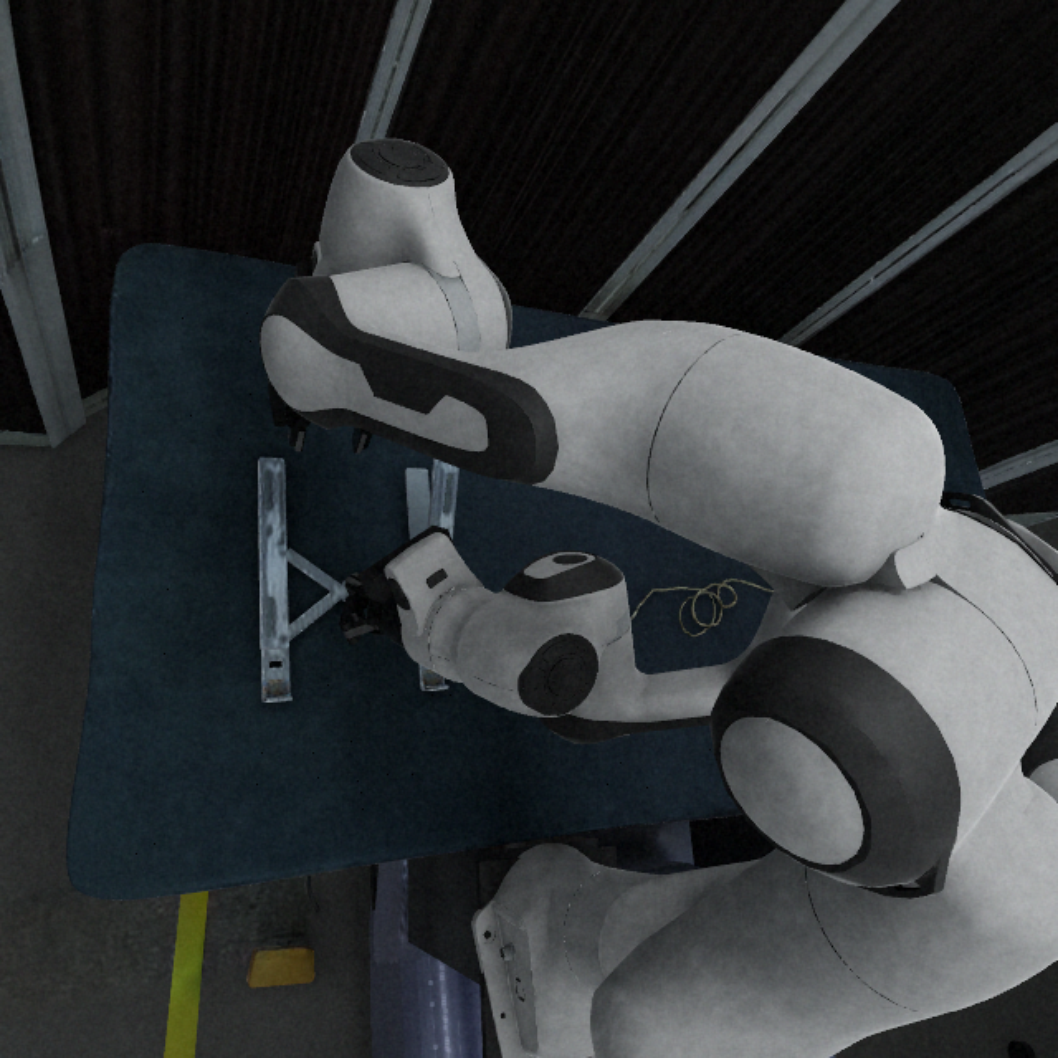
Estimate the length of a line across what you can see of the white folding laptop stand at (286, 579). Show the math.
Physical size ≈ 7.9 cm
Edge pixels: (259, 580), (333, 579)
Size in pixels = √((333 − 259)² + (580 − 579)²) = 74 px
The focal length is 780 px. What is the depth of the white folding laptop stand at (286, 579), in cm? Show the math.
Depth = focal length × physical size ÷ size in pixels = 780 × 7.9 ÷ 74 = 83.3 cm
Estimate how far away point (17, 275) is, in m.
1.015
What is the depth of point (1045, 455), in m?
1.854
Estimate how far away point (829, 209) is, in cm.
156.8
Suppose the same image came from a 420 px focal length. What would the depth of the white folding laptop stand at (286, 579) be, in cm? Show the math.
Depth = focal length × physical size ÷ size in pixels = 420 × 7.9 ÷ 74 = 44.8 cm
